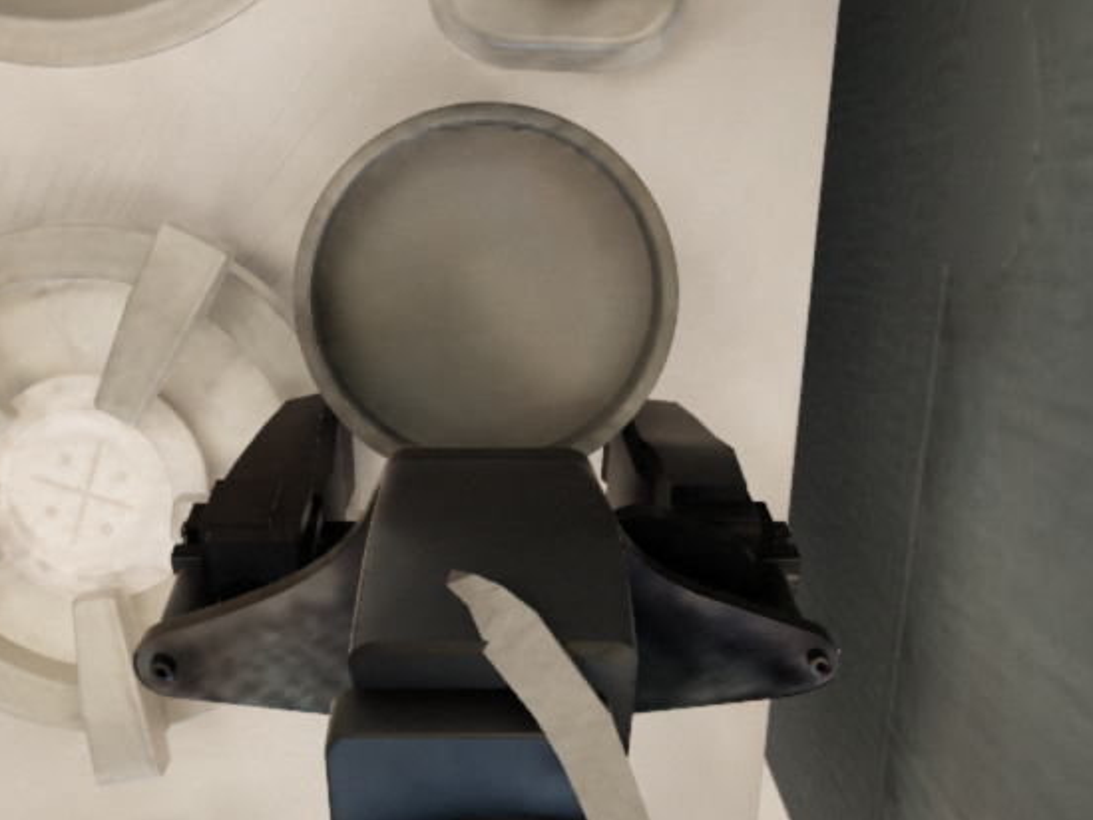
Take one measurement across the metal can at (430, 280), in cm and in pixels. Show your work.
True size ≈ 6.4 cm
Edges: (293, 283), (678, 275)
Size in the image = √((678 − 293)² + (283 − 275)²) = 385 px
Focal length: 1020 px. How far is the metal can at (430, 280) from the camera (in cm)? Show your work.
Depth = focal length × true size / size in the image = 1020 × 6.4 / 385 = 17.0 cm
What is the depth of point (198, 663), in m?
0.147
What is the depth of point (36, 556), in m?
0.250
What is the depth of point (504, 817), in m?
0.103
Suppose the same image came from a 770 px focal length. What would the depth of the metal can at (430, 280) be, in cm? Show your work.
Depth = focal length × true size / size in the image = 770 × 6.4 / 385 = 12.8 cm
